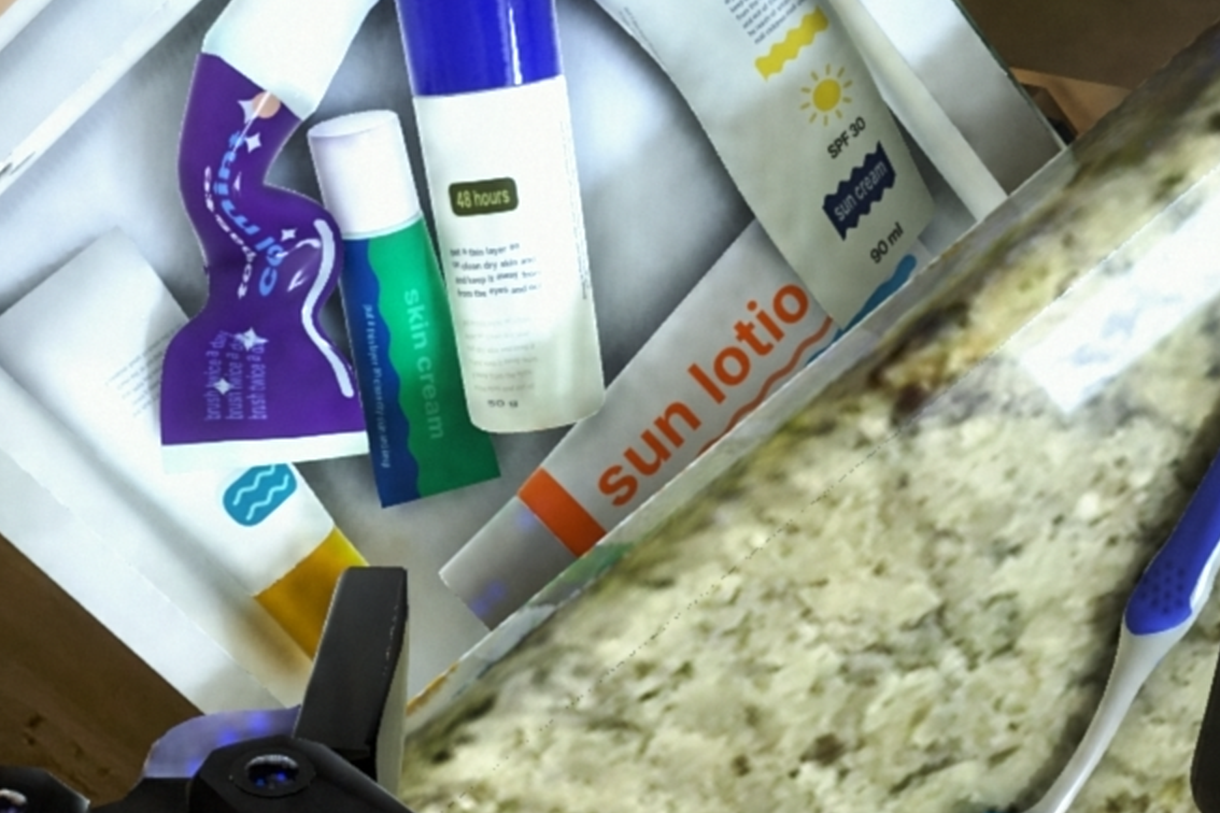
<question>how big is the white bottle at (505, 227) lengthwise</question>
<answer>0.08 meters</answer>
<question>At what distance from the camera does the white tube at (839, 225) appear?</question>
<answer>0.39 meters</answer>
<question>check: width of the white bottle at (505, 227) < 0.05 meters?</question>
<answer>yes</answer>
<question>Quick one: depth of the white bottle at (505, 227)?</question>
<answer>0.36 meters</answer>
